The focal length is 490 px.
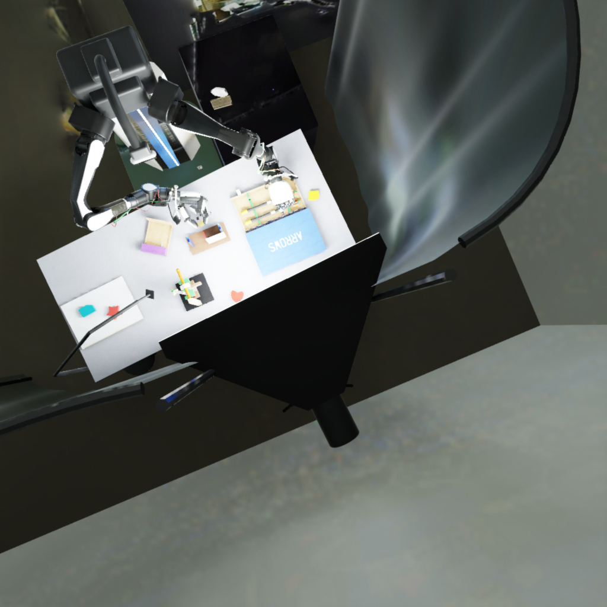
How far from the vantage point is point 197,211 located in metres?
2.016

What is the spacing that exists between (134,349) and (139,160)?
2.794 ft

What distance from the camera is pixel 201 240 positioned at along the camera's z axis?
2144mm

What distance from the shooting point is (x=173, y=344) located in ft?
4.529

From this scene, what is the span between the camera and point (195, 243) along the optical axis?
2.142 metres

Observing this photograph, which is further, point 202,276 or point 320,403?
point 202,276

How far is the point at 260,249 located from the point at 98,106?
2.660 feet

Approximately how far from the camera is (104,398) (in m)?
0.826

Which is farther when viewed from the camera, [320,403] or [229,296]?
[229,296]

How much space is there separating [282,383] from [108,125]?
109.5 centimetres

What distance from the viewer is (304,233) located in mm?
2128

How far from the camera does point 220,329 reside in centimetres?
138.9

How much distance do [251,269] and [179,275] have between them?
0.357 meters

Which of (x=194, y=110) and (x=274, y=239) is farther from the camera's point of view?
(x=274, y=239)

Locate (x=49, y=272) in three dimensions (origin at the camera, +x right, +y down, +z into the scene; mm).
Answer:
(-1106, -136, 2118)

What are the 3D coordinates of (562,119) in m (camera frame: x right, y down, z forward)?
(0.476, -0.338, 0.892)

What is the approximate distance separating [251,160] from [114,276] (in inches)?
31.21

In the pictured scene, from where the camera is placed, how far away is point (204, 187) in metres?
2.170

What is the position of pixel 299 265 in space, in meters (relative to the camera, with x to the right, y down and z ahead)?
(-0.020, -0.168, 2.172)

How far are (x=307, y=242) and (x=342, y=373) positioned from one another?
0.704m

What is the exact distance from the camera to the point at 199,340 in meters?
1.384
